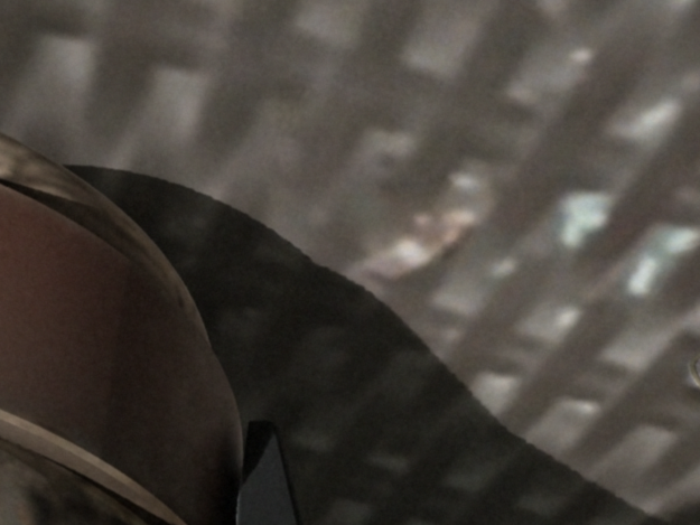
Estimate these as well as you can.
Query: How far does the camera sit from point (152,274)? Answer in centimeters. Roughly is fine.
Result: About 11cm.
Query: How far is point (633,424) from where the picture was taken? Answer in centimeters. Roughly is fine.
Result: Roughly 18cm.
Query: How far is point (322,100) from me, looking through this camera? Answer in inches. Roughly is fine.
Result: Looks like 5in.
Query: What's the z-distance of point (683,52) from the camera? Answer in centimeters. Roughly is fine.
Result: Maybe 13cm.
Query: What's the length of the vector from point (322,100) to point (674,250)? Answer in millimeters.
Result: Around 64mm.
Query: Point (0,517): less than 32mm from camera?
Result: nope
